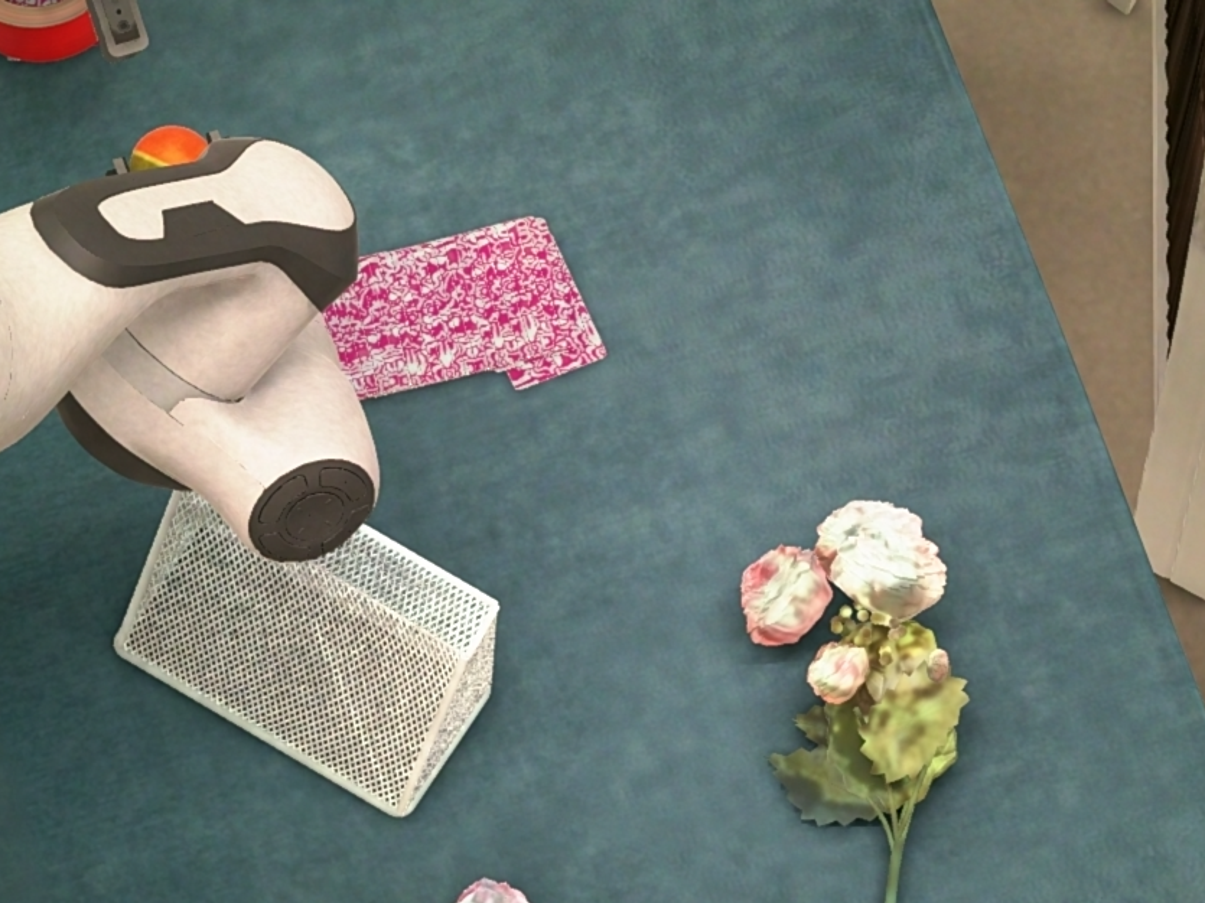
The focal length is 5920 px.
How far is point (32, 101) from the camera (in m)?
3.504
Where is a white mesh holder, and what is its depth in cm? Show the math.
Position in the image: (183, 511)
Edges: (154, 539), (470, 723)
Span in the image = sqrt((470 - 154)^2 + (723 - 539)^2) = 366 px
Actual span ≈ 20.5 cm
Distance from the camera = focal length * actual span / span in the image = 5920 * 20.5 / 366 = 331.6 cm
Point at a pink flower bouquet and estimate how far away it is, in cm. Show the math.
Position in the image: (902, 696)
Edges: (832, 512), (896, 902)
Span in the image = sqrt((896 - 832)^2 + (902 - 512)^2) = 395 px
Actual span ≈ 22.1 cm
Distance from the camera = focal length * actual span / span in the image = 5920 * 22.1 / 395 = 331.2 cm
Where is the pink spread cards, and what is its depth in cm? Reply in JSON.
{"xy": [419, 274], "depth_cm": 346.0}
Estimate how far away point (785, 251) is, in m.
3.476
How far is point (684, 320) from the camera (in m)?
3.456
